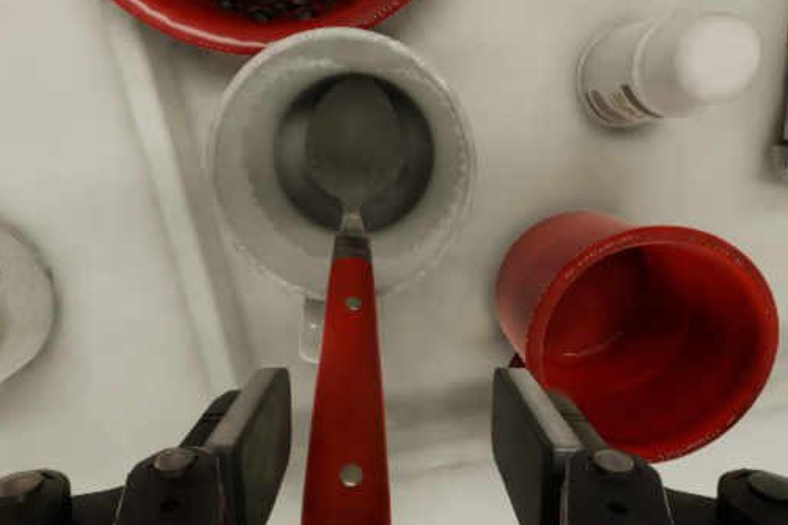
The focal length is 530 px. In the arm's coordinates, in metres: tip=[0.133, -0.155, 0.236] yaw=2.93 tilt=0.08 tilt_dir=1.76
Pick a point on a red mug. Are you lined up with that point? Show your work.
Red mug: at (659, 362)
Spot straight below the gripper: (379, 256)
Offset right in the image ≈ 0.126 m
Offset up in the image ≈ -0.042 m
Image right, in the arm's axes = (cos(yaw), sin(yaw)) = (cos(2.93), sin(2.93)) = (-0.978, 0.210)
Image up, in the arm's axes = (-sin(yaw), cos(yaw)) = (-0.210, -0.978)
Move = offset right * image right + offset up * image up = 0.126 * (-0.978, 0.210) + (-0.042) * (-0.210, -0.978) = (-0.114, 0.068) m
Target = tip + move = (0.133, -0.155) + (-0.114, 0.068) = (0.019, -0.087) m
Length of the move = sqrt((-0.114)^2 + 0.068^2) = 0.133 m
Lined up (within 0.02 m)? 0.133 >= 0.02, so no
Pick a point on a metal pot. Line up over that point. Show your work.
Metal pot: at (8, 288)
Spot straight below the gripper: (379, 256)
Offset right in the image ≈ -0.164 m
Offset up in the image ≈ -0.007 m
Image right, in the arm's axes = (cos(yaw), sin(yaw)) = (cos(2.93), sin(2.93)) = (-0.978, 0.210)
Image up, in the arm's axes = (-sin(yaw), cos(yaw)) = (-0.210, -0.978)
Move = offset right * image right + offset up * image up = -0.164 * (-0.978, 0.210) + (-0.007) * (-0.210, -0.978) = (0.162, -0.028) m
Target = tip + move = (0.133, -0.155) + (0.162, -0.028) = (0.295, -0.183) m
Length of the move = sqrt(0.162^2 + (-0.028)^2) = 0.164 m
Already lined up (within 0.02 m)? 0.164 >= 0.02, so no
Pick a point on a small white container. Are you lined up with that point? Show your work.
Small white container: at (725, 55)
Spot straight below the gripper: (379, 256)
Offset right in the image ≈ 0.113 m
Offset up in the image ≈ 0.086 m
Image right, in the arm's axes = (cos(yaw), sin(yaw)) = (cos(2.93), sin(2.93)) = (-0.978, 0.210)
Image up, in the arm's axes = (-sin(yaw), cos(yaw)) = (-0.210, -0.978)
Move = offset right * image right + offset up * image up = 0.113 * (-0.978, 0.210) + 0.086 * (-0.210, -0.978) = (-0.129, -0.060) m
Target = tip + move = (0.133, -0.155) + (-0.129, -0.060) = (0.004, -0.215) m
Length of the move = sqrt((-0.129)^2 + (-0.060)^2) = 0.142 m
Lined up (within 0.02 m)? 0.142 >= 0.02, so no
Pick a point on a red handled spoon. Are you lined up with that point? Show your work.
Red handled spoon: at (335, 146)
Spot straight below the gripper: (379, 256)
Offset right in the image ≈ -0.019 m
Offset up in the image ≈ 0.054 m
Image right, in the arm's axes = (cos(yaw), sin(yaw)) = (cos(2.93), sin(2.93)) = (-0.978, 0.210)
Image up, in the arm's axes = (-sin(yaw), cos(yaw)) = (-0.210, -0.978)
Move = offset right * image right + offset up * image up = -0.019 * (-0.978, 0.210) + 0.054 * (-0.210, -0.978) = (0.007, -0.057) m
Target = tip + move = (0.133, -0.155) + (0.007, -0.057) = (0.140, -0.212) m
Length of the move = sqrt(0.007^2 + (-0.057)^2) = 0.057 m
Lined up (within 0.02 m)? 0.057 >= 0.02, so no
